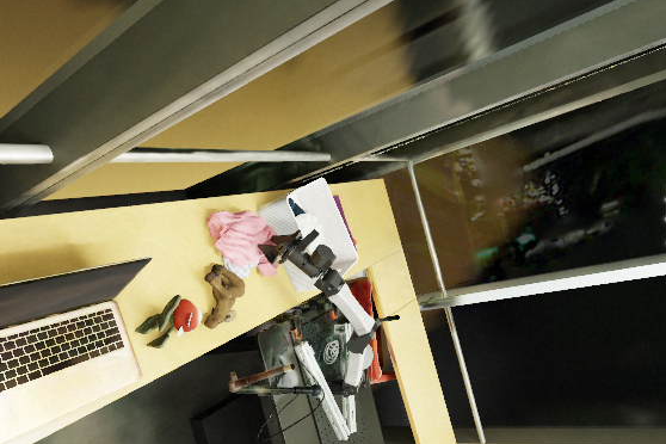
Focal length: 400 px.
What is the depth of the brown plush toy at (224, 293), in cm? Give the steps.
Physical size ≈ 17.2 cm
Opposite edges: (224, 267), (224, 321)
Size in the image = 321 − 267 = 54 px
Distance = focal length × physical size / size in the image = 400 × 17.2 / 54 = 127.4 cm
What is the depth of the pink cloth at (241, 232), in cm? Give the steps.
Physical size ≈ 18.0 cm
Opposite edges: (241, 211), (241, 266)
Size in the image = 266 − 211 = 55 px
Distance = focal length × physical size / size in the image = 400 × 18.0 / 55 = 130.9 cm
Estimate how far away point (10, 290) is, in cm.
69.2
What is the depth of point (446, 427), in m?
2.68
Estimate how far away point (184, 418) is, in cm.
189.4
